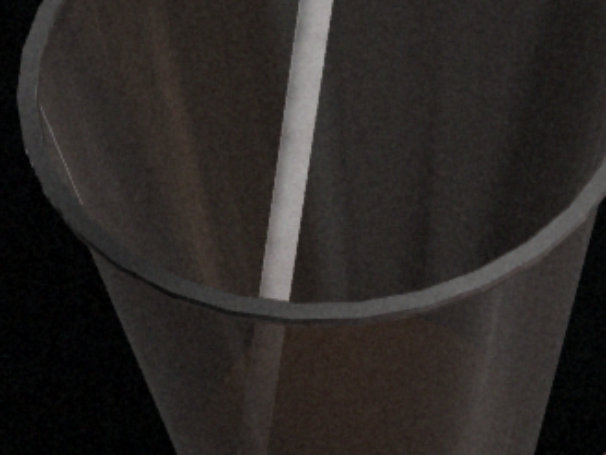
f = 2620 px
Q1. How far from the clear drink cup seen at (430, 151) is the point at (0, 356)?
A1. Straight line: 95 mm.

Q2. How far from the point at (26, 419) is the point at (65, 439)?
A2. Straight line: 9 mm.

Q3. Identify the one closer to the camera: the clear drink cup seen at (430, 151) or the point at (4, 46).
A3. The clear drink cup seen at (430, 151) is closer to the camera.

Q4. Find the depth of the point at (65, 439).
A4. That's 485 mm.

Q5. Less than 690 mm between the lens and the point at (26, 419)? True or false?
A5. true

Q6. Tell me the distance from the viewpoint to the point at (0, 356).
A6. That's 497 mm.

